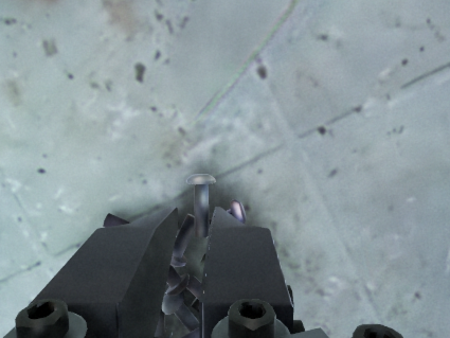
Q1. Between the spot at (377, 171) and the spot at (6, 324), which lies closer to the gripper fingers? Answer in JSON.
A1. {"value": "spot at (377, 171)"}

